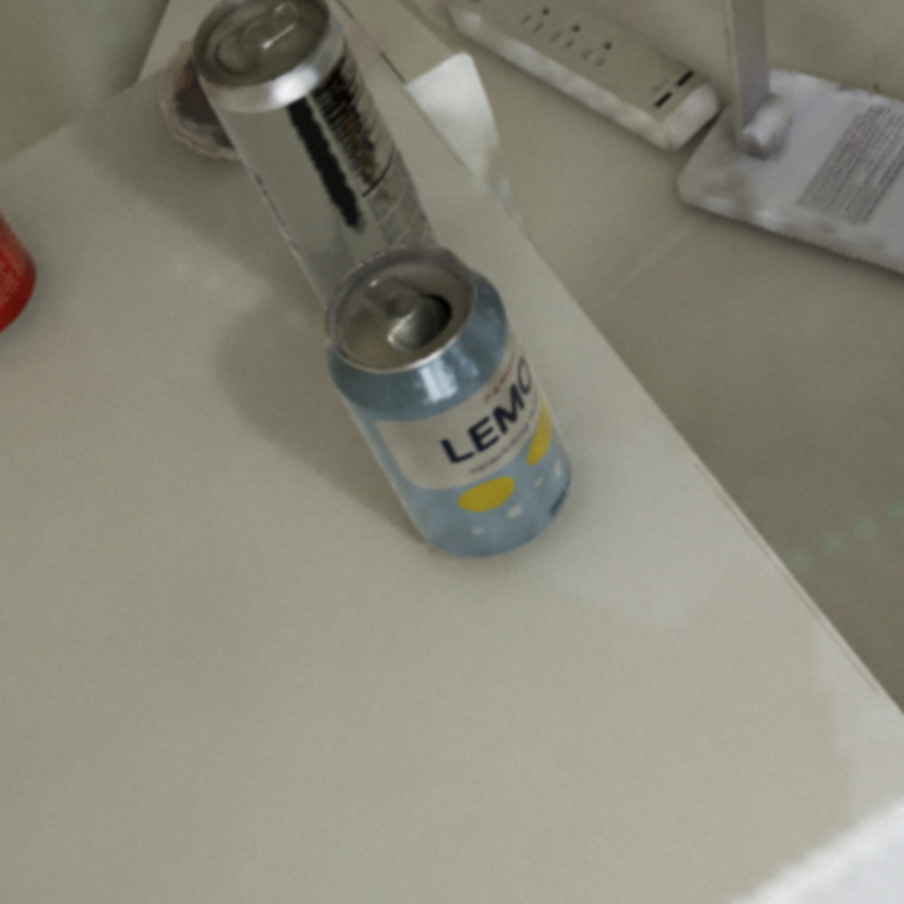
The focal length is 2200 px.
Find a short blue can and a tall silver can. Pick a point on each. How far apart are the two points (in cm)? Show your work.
Short blue can: at (481, 477), depth ≈ 78.5 cm
Tall silver can: at (287, 31), depth ≈ 80.5 cm
Offset in the image plane ≈ 17.8 cm
Depth offset = 80.5 − 78.5 = 2.0 cm
Total distance = √(offset in the image plane² + depth offset²) = √(17.8² + 2.0²) = 17.9 cm
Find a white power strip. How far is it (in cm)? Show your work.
Location: (550, 23)
Edge pixels: (561, 90), (602, 19)
Size in the image = √((602 − 561)² + (90 − 19)²) = 82 px
Actual size ≈ 5.1 cm
Depth = focal length × actual size / size in the image = 2200 × 5.1 / 82 = 136.8 cm
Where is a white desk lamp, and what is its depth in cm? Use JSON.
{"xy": [876, 170], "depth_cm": 126.9}
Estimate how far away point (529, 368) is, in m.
0.79
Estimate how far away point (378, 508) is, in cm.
86.1
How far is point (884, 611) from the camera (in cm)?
112.5
